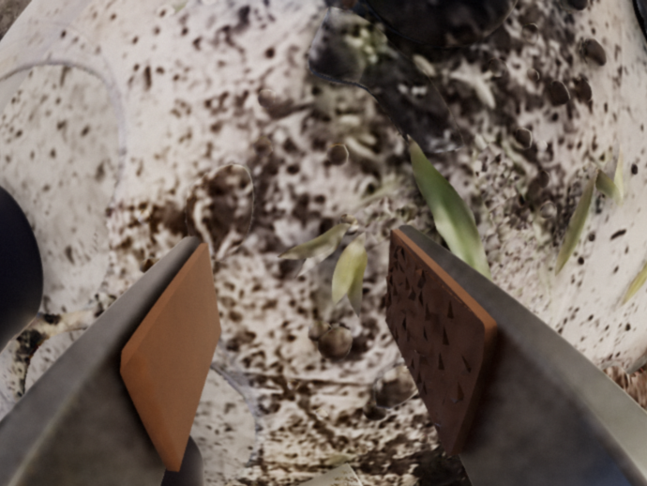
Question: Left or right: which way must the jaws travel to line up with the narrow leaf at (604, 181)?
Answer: Right

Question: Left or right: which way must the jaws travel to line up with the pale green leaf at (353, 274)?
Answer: Right

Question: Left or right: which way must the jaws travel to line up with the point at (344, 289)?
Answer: Right

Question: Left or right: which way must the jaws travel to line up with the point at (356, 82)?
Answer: Right

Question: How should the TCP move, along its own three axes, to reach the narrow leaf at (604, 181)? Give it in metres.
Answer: Right 0.14 metres, up 0.03 metres and forward 0.04 metres

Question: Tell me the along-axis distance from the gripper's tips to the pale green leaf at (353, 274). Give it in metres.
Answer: 0.04 metres

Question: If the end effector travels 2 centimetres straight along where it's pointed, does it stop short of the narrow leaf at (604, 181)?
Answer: Yes

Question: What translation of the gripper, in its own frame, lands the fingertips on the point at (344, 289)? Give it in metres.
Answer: Right 0.02 metres, down 0.02 metres and forward 0.04 metres

